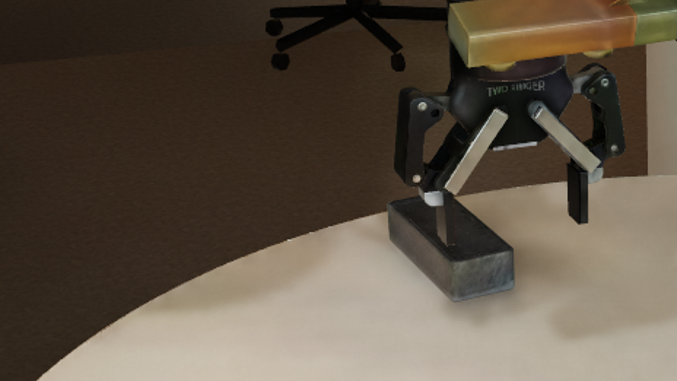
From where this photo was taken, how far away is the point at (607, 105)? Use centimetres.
111.4
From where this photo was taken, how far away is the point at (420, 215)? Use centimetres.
128.0
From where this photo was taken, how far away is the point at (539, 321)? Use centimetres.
117.2
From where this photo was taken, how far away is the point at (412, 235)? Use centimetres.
126.0
